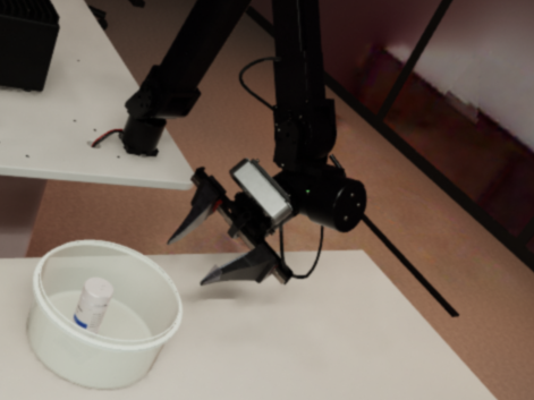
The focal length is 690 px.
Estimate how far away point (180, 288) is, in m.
0.868
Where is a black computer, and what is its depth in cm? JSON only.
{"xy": [18, 19], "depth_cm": 105.8}
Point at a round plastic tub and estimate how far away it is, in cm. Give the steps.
Location: (124, 363)
Opposite edges: (30, 305), (178, 326)
Span in the image = sqrt((178 - 30)^2 + (326 - 305)^2) = 149 px
Actual span: about 15.0 cm
Depth = focal length * actual span / span in the image = 690 * 15.0 / 149 = 69.5 cm
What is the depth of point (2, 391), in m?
0.651
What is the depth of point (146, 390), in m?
0.713
